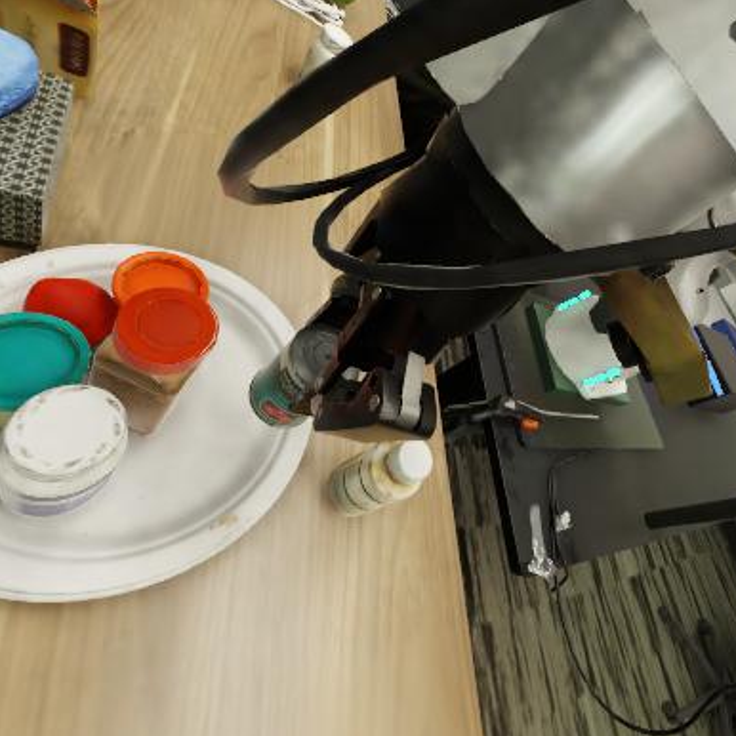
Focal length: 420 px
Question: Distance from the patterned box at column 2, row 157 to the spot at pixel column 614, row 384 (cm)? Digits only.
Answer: 82.4

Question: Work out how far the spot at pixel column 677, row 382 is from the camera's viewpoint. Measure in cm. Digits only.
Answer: 13.8

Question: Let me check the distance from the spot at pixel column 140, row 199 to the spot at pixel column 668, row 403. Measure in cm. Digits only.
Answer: 40.5

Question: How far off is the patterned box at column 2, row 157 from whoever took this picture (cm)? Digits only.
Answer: 27.3

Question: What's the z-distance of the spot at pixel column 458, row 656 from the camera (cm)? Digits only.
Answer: 35.4

